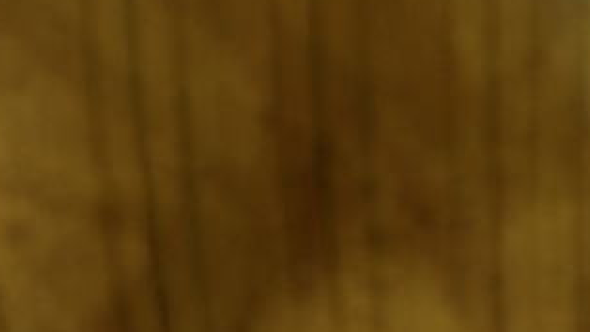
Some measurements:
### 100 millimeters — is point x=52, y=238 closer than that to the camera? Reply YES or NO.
YES

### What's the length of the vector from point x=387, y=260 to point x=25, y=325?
15 millimeters

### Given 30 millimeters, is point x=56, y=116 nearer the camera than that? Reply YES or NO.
NO

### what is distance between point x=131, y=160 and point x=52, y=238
4 millimeters

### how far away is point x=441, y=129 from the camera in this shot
69 millimeters

